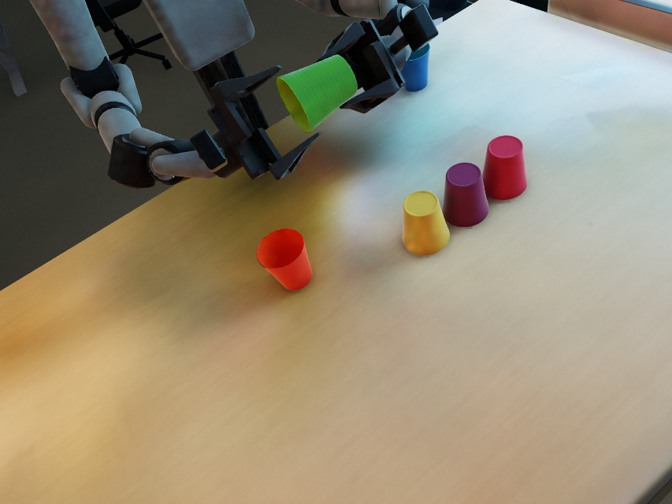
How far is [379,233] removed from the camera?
0.766m

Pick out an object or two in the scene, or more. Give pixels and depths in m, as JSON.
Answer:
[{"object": "pinkish-red plastic cup", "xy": [502, 172], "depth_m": 0.703}, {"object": "purple plastic cup", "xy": [464, 194], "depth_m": 0.681}, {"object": "red plastic cup", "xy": [296, 268], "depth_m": 0.687}, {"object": "green plastic cup", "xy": [333, 81], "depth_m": 0.554}, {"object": "yellow plastic cup", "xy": [420, 223], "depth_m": 0.667}]

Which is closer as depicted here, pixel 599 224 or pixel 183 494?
pixel 183 494

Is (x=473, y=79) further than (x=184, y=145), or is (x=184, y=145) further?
(x=473, y=79)

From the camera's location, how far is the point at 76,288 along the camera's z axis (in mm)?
873

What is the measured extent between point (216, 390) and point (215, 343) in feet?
0.253

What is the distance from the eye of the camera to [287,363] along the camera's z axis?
66.7 centimetres

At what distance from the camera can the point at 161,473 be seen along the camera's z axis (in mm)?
618

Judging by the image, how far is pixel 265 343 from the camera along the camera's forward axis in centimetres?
69.6

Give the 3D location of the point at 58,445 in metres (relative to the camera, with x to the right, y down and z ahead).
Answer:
(-0.409, 0.286, 0.684)

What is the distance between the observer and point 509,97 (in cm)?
88.5

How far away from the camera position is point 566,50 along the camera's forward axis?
92.6 cm

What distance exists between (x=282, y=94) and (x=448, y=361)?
41.8 centimetres

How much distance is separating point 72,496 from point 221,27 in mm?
844

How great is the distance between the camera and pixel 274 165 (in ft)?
1.893

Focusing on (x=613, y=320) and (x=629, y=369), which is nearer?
(x=629, y=369)

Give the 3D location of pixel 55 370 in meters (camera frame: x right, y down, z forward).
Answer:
(-0.465, 0.197, 0.769)

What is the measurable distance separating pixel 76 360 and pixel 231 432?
1.079ft
